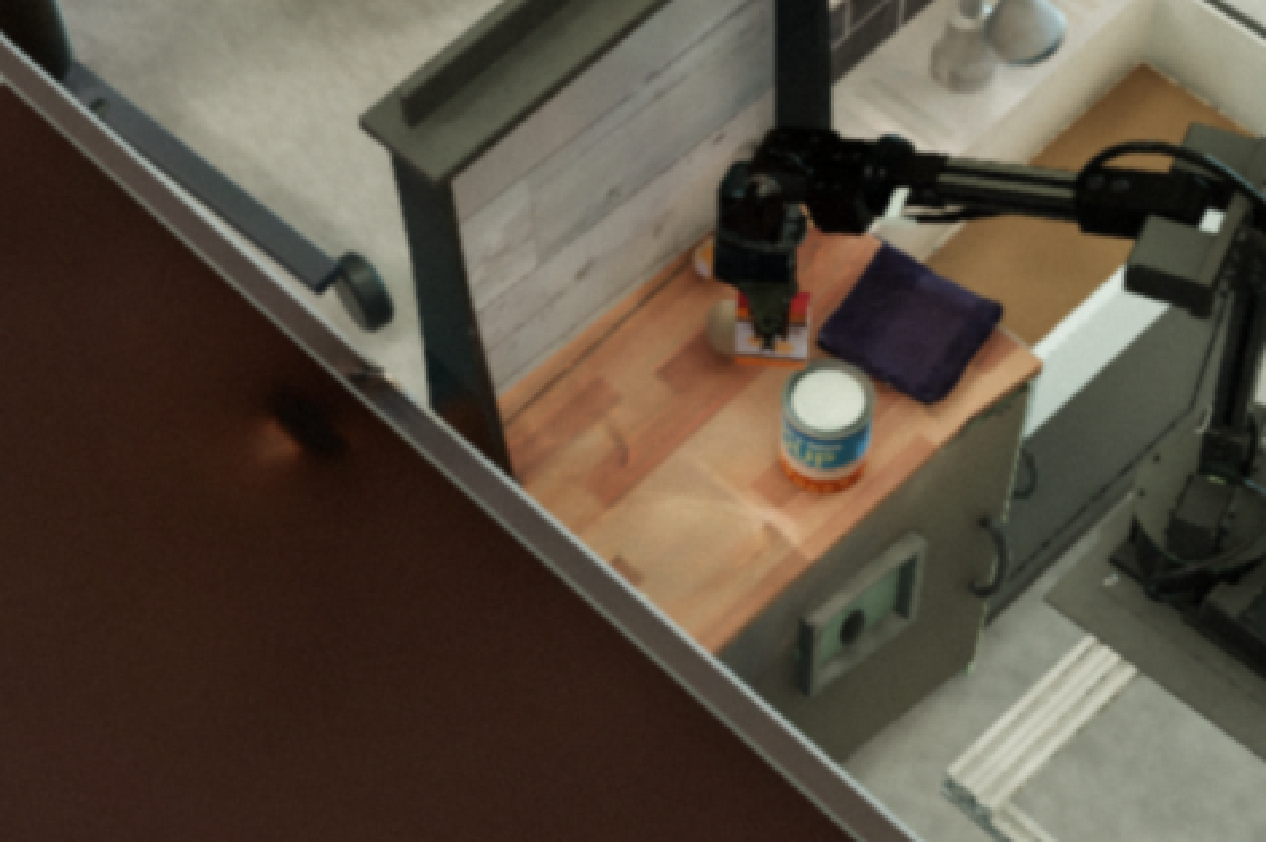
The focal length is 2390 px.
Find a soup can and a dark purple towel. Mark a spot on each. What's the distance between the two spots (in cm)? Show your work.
Soup can: at (824, 400), depth ≈ 168.1 cm
Dark purple towel: at (932, 325), depth ≈ 178.1 cm
Gap across the image ≈ 11.8 cm
Depth gap = 178.1 - 168.1 = 10.0 cm
Distance = √(gap across the image² + depth gap²) = √(11.8² + 10.0²) = 15.5 cm
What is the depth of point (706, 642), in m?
1.693
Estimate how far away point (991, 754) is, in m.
1.574
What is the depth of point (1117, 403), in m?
2.056
